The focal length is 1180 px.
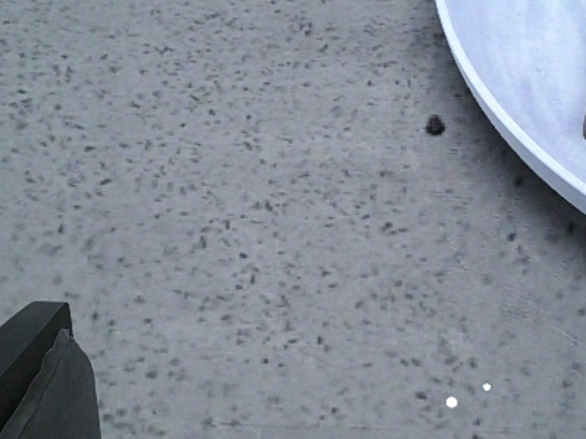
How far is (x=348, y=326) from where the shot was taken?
11.40 inches

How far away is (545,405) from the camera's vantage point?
10.85 inches

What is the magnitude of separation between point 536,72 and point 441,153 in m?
0.040

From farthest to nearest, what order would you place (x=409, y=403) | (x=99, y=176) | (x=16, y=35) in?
1. (x=16, y=35)
2. (x=99, y=176)
3. (x=409, y=403)

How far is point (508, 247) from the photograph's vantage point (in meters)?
0.305

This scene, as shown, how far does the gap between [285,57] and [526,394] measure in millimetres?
128

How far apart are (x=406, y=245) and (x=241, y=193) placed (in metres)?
0.047

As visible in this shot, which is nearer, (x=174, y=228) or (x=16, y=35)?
(x=174, y=228)

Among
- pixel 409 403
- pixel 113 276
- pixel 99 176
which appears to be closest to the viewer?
pixel 409 403

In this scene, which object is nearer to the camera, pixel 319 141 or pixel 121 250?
pixel 121 250

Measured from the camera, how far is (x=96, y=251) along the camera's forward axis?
304mm

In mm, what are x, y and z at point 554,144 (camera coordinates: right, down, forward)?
(71, -20, 316)

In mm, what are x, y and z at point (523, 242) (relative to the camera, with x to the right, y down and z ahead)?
(60, 6, 306)

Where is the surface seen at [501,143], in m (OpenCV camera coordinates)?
(0.059, -0.021, 0.328)

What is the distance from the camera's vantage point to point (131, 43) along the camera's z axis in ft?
1.152

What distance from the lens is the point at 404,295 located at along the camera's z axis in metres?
0.295

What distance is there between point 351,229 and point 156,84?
0.249 ft

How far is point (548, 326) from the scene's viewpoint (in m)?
0.289

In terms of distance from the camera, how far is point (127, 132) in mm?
329

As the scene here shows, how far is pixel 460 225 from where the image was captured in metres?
0.309

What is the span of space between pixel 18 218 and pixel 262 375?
8.0cm

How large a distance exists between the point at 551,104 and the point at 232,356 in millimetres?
118
